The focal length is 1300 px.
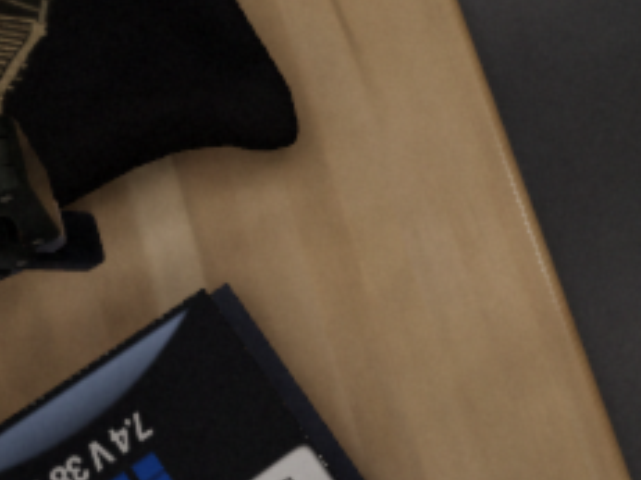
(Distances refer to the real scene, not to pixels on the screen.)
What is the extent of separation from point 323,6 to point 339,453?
0.252 meters

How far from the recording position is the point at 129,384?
0.611 meters

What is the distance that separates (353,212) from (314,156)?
1.48 inches

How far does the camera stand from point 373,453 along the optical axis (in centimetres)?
66.1

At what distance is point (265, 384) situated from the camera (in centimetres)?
61.2

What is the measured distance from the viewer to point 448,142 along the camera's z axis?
71.0cm

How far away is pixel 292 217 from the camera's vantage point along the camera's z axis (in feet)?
2.285

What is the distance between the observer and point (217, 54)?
68.1 cm

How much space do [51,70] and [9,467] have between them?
0.192 meters

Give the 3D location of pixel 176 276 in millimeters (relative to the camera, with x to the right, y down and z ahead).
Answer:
(-74, 18, 687)

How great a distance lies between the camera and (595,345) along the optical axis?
5.617 feet

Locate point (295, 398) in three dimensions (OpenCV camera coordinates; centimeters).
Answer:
(-1.1, 7.6, 64.8)

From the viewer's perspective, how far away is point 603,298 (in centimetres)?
173.0

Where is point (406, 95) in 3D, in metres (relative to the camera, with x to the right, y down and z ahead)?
(0.048, -0.080, 0.718)

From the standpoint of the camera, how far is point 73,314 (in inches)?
26.79
